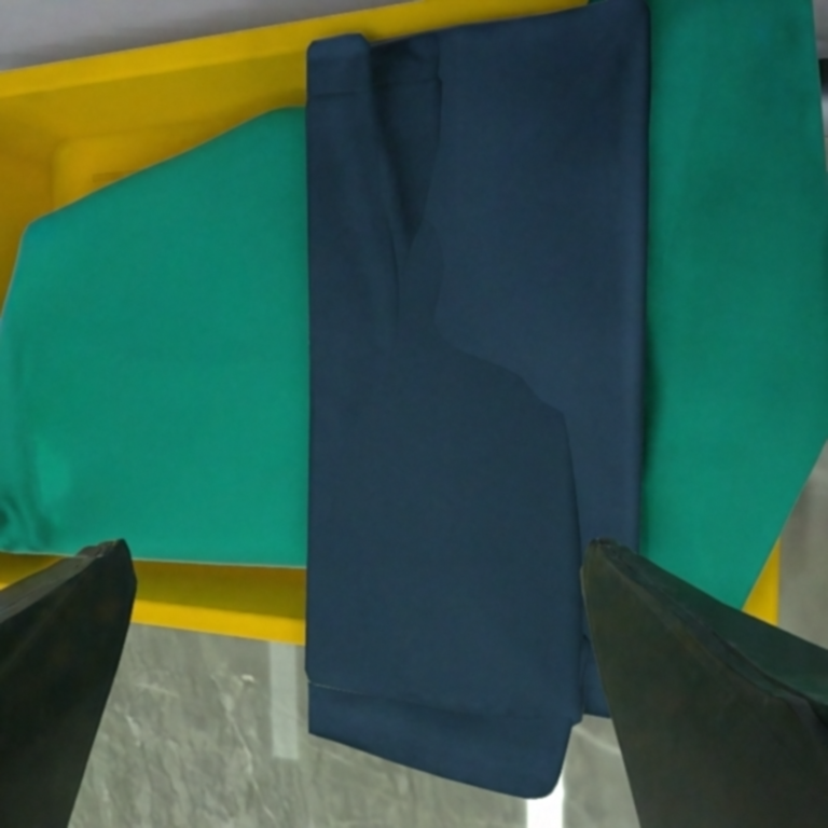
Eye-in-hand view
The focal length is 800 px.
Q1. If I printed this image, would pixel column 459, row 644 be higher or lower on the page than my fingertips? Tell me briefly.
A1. Pixel column 459, row 644 is lower in the image.

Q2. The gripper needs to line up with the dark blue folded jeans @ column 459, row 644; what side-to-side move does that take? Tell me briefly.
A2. Something like 2.7 cm right.

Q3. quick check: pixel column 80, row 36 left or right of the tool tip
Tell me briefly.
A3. Left!

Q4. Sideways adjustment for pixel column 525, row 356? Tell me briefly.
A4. About 5.1 cm right.

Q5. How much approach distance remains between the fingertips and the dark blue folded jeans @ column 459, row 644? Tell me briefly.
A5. Roughly 5.8 cm ahead of the tips.

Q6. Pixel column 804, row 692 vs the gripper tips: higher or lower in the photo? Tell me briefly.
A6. Pixel column 804, row 692 is lower in the photo.

